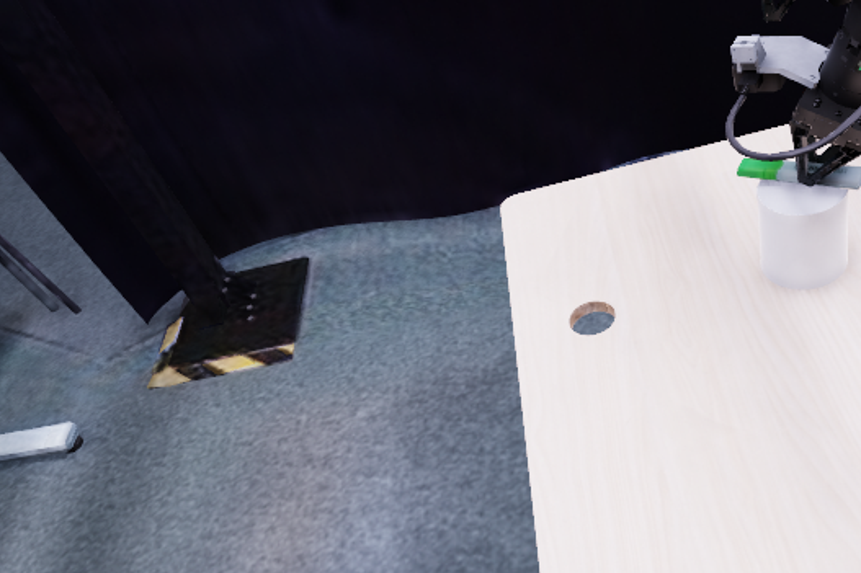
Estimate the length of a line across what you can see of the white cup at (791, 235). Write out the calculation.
Actual size ≈ 8.2 cm
Opposite edges: (759, 235), (847, 235)
Size in the image = 847 - 759 = 88 px
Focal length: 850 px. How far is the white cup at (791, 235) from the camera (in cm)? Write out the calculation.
Distance from the camera = focal length * actual size / size in the image = 850 * 8.2 / 88 = 79.2 cm
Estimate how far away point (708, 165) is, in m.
1.01
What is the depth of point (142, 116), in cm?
192.3
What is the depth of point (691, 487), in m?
0.72
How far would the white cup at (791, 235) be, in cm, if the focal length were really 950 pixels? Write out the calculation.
Distance from the camera = focal length * actual size / size in the image = 950 * 8.2 / 88 = 88.5 cm
